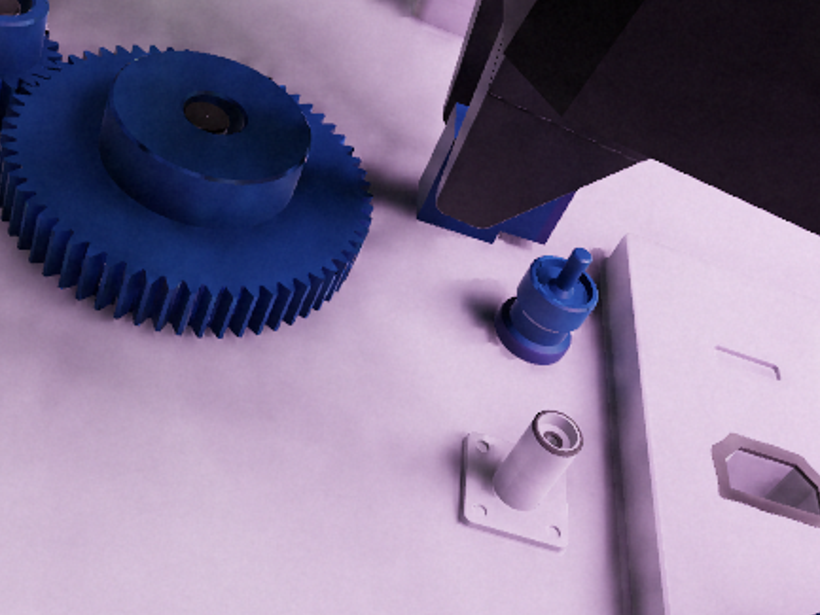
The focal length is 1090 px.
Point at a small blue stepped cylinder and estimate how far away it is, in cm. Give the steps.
Location: (569, 296)
Endpoints: (514, 355), (588, 252)
Span in pixels = sqrt((588 - 514)**2 + (355 - 252)**2) = 127 px
True span ~ 2.3 cm
Distance from the camera = focal length * true span / span in pixels = 1090 * 2.3 / 127 = 19.7 cm
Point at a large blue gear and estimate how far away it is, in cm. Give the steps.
Location: (101, 214)
Endpoints: (0, 142), (365, 241)
Span in pixels = sqrt((365 - 0)**2 + (241 - 142)**2) = 378 px
True span ~ 6.0 cm
Distance from the camera = focal length * true span / span in pixels = 1090 * 6.0 / 378 = 17.3 cm
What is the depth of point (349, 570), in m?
0.152
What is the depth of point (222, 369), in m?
0.168
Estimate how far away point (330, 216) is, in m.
0.188
